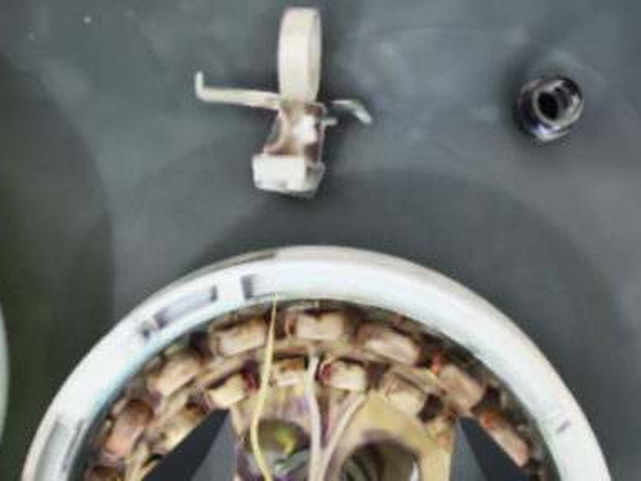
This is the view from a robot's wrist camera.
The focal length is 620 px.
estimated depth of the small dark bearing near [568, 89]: 0.231 m
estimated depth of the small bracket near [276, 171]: 0.226 m
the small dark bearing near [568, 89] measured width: 0.026 m
